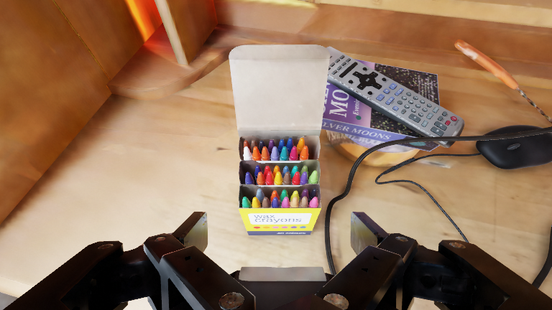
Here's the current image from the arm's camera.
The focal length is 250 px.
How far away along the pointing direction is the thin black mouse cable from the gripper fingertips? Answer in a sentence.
Projected onto the approach axis, the distance from the fingertips to the thin black mouse cable comes to 5.1 inches.

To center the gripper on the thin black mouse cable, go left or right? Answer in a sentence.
Relative to the gripper, the thin black mouse cable is on the right.

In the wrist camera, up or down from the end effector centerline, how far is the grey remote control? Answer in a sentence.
The gripper-frame vertical offset from the gripper line to the grey remote control comes out to 3.7 inches up.

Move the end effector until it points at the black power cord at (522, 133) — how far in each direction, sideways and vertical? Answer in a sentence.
To center the black power cord at (522, 133) on the tool axis, the gripper moves 9.2 inches right and 2.1 inches up.

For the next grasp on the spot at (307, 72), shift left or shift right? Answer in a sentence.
From the hand's current position, the spot at (307, 72) is to the right.

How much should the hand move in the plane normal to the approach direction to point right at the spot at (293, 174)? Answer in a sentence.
To center the spot at (293, 174) on the tool axis, the gripper moves 0.5 inches right and 0.7 inches up.

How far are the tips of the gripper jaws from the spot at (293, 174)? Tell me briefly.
Distance from the fingertips to the spot at (293, 174): 2.7 inches.

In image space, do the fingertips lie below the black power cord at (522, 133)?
Yes.

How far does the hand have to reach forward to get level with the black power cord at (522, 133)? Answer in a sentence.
Along where the gripper points, the separation between its tips and the black power cord at (522, 133) is 3.4 inches.

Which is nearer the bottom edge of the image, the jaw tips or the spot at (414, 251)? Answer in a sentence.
The spot at (414, 251) is closer to the bottom edge than the jaw tips.

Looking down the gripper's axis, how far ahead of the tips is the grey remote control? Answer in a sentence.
Looking down the gripper's axis, the fingertips are behind the grey remote control by 5.4 inches.

